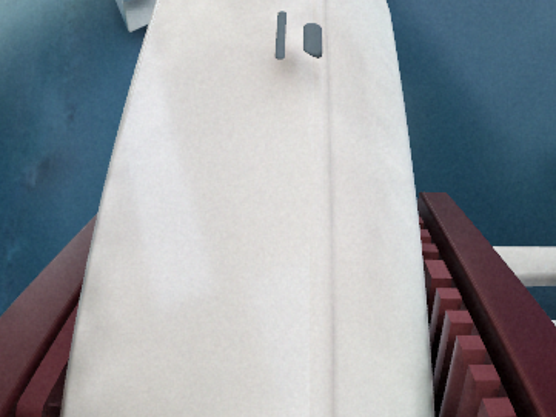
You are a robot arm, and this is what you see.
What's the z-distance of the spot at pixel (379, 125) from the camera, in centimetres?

6.0

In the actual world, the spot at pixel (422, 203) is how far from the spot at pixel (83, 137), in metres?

0.260

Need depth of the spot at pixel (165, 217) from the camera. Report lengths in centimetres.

4.3

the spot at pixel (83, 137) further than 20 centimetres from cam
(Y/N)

Y

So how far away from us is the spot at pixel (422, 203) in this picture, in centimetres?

7.2

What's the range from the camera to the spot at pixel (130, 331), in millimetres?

38

